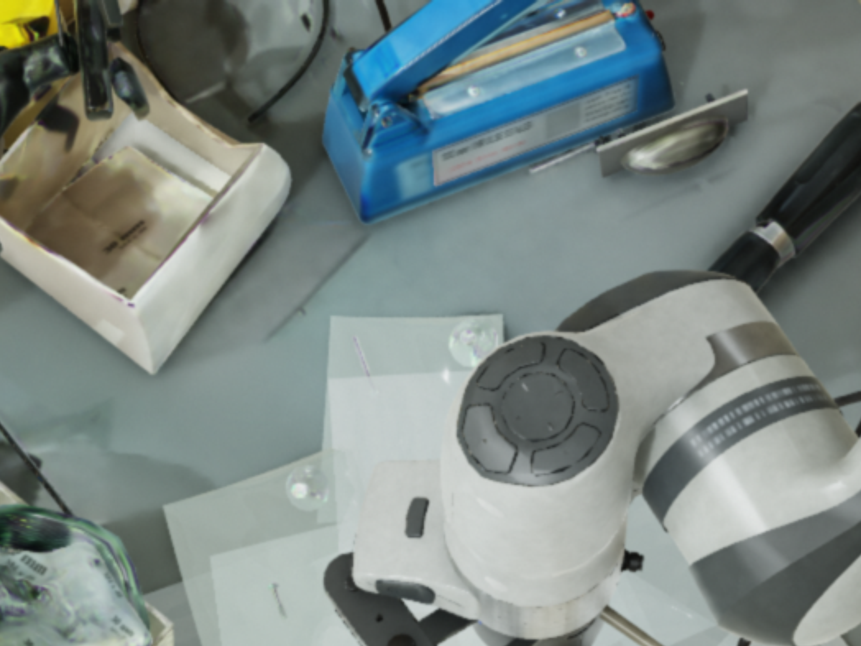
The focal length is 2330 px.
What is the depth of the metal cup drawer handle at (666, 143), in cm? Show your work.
Actual size ≈ 10.5 cm
Edges: (599, 169), (747, 112)
Apparent size = √((747 - 599)² + (169 - 112)²) = 159 px
Depth = focal length × actual size / apparent size = 2330 × 10.5 / 159 = 153.9 cm
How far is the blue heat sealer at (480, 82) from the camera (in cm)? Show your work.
Actual size ≈ 22.1 cm
Edges: (322, 142), (653, 17)
Apparent size = √((653 - 322)² + (142 - 17)²) = 354 px
Depth = focal length × actual size / apparent size = 2330 × 22.1 / 354 = 145.5 cm
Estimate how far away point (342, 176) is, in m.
1.47
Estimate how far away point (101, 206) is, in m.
1.45
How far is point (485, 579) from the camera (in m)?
1.09
